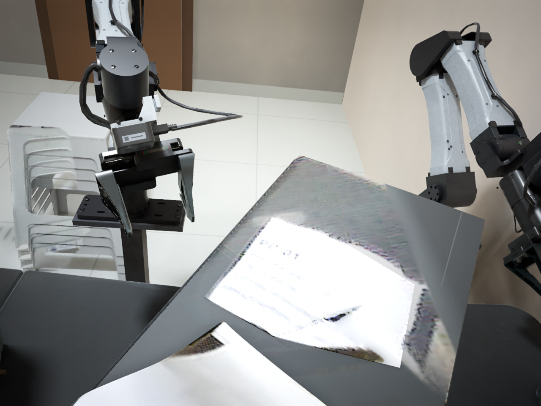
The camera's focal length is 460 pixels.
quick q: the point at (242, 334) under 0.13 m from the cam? No.
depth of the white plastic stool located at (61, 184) ~1.490 m.
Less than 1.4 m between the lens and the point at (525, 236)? Yes.
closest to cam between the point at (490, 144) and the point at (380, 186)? The point at (380, 186).
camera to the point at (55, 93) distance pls ~1.603 m.
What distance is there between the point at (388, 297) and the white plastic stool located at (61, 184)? ~1.403 m.
